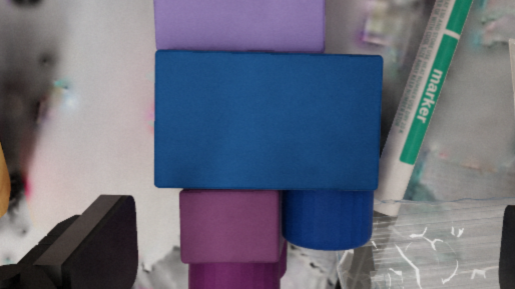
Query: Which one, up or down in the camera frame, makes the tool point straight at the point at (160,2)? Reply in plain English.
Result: In the picture, up.
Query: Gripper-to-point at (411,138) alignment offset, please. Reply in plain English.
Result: 3.3 centimeters to the right and 0.1 centimeters up, roughly.
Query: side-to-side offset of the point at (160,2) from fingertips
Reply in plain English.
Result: Maybe 4.7 centimeters to the left.
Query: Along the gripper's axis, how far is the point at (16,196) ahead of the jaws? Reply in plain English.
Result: About 8.4 centimeters, forward only.
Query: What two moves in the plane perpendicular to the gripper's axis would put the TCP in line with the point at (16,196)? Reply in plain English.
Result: To line the gripper up with the point at (16,196) in its own frame, it should move 12.0 centimeters to the left and 2.7 centimeters down.
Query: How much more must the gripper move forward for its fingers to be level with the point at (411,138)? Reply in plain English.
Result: 7.6 centimeters from the fingertips.
